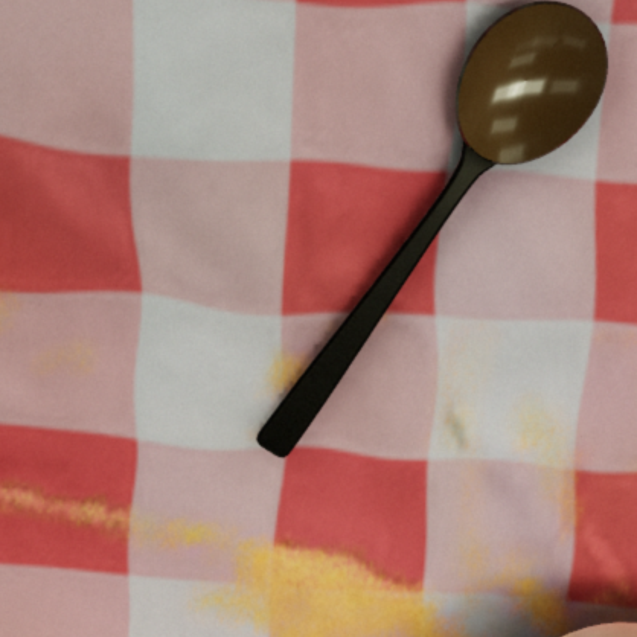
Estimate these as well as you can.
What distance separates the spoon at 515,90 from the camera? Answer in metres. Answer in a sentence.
The depth of the spoon at 515,90 is 0.432 metres.
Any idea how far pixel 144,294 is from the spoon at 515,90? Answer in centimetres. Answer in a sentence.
The distance of pixel 144,294 from the spoon at 515,90 is about 11.0 centimetres.
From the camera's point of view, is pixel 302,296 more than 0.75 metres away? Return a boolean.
False
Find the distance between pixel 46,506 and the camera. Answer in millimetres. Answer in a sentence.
The z-distance from the camera to pixel 46,506 is 453 millimetres.
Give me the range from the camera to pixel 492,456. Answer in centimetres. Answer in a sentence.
The estimated depth of pixel 492,456 from the camera is 45.7 centimetres.
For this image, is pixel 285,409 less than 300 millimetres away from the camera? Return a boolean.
False
